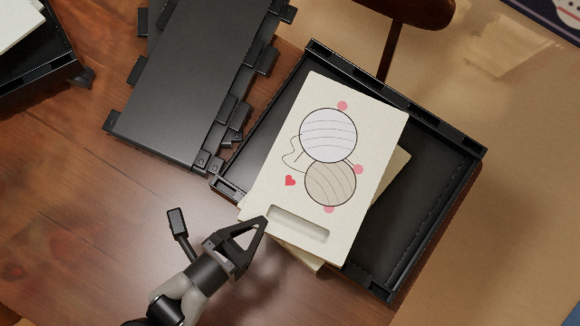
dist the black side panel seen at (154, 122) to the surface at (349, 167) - 0.38 m
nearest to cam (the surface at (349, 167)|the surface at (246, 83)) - The surface at (349, 167)
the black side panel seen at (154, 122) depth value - 1.40 m
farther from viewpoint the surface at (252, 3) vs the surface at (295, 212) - The surface at (252, 3)
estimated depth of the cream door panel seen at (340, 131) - 1.25 m
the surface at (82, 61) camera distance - 1.47 m
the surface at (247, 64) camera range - 1.42 m
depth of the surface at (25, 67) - 1.38 m
